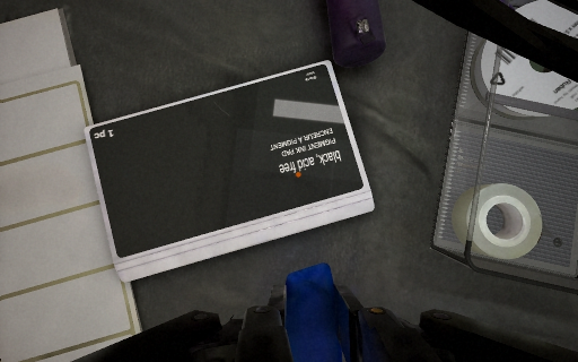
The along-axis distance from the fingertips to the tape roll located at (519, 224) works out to 6.4 centimeters.
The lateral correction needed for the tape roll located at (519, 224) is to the right.
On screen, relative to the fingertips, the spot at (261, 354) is lower.
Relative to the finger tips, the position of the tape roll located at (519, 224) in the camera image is higher.
